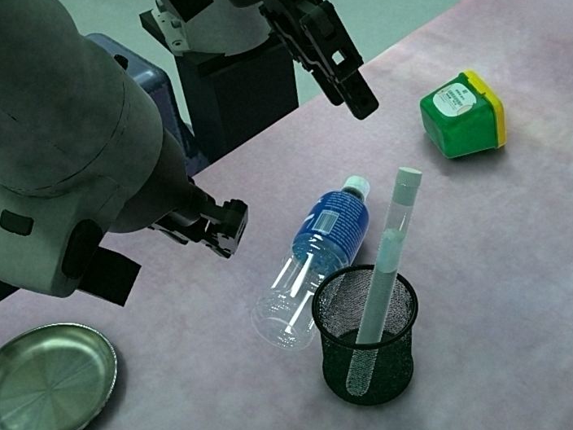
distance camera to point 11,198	0.381 m.
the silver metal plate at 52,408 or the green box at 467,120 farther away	The green box.
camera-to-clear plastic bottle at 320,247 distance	0.701 m.
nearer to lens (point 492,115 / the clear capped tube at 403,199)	The clear capped tube at 403,199.
